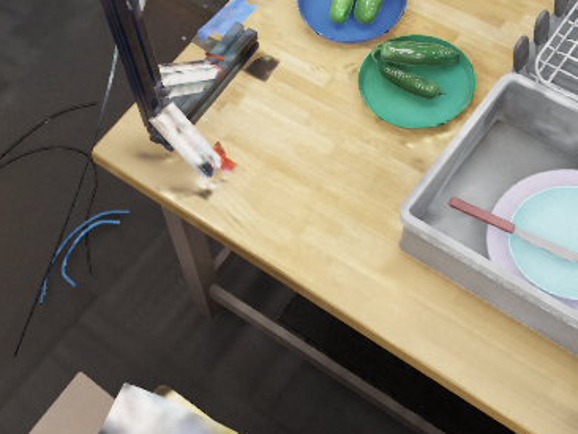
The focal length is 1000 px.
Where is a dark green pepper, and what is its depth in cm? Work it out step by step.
Pixel: (435, 59)
Edges: (372, 50), (459, 56)
Size in the image = √((459 - 372)² + (56 - 50)²) = 87 px
Physical size ≈ 13.7 cm
Depth = focal length · physical size / size in the image = 1000 · 13.7 / 87 = 157.5 cm
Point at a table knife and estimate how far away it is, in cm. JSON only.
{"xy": [457, 205], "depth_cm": 143.5}
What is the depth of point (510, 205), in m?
1.455
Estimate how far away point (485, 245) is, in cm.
144.0
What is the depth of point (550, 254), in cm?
141.5
